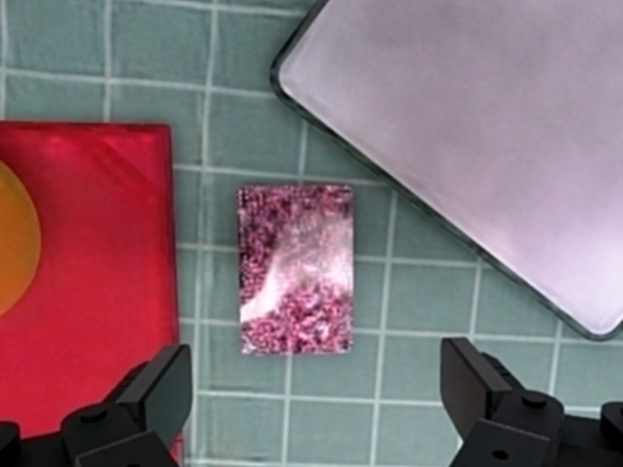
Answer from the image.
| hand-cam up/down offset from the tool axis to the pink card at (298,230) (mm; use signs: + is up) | 31 |
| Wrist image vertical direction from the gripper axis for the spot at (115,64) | up |
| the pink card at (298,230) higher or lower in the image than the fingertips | higher |
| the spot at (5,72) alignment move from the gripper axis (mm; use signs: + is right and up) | [-144, 107] |
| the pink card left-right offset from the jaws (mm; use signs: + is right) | -9 |
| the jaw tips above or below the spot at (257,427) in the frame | above |
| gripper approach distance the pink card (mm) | 86 |
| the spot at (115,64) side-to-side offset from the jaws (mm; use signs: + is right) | -94 |
